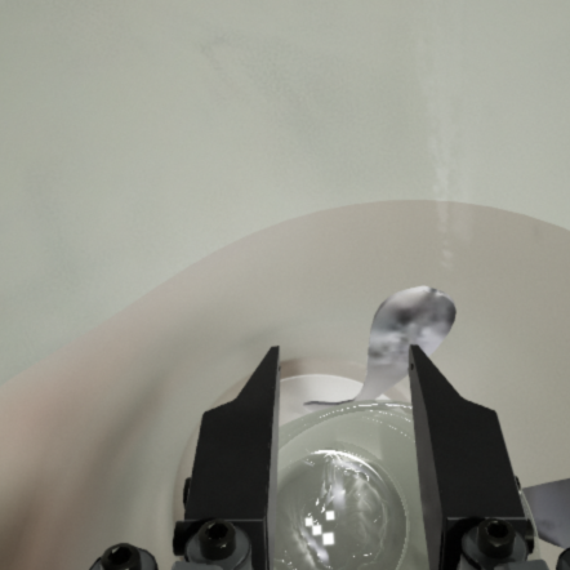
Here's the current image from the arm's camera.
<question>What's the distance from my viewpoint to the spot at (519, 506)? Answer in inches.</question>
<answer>4.8 inches.</answer>
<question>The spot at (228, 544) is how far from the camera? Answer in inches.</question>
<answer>4.4 inches.</answer>
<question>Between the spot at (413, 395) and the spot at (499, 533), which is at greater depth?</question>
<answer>The spot at (413, 395).</answer>
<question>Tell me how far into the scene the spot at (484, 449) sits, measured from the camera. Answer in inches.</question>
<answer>5.2 inches.</answer>
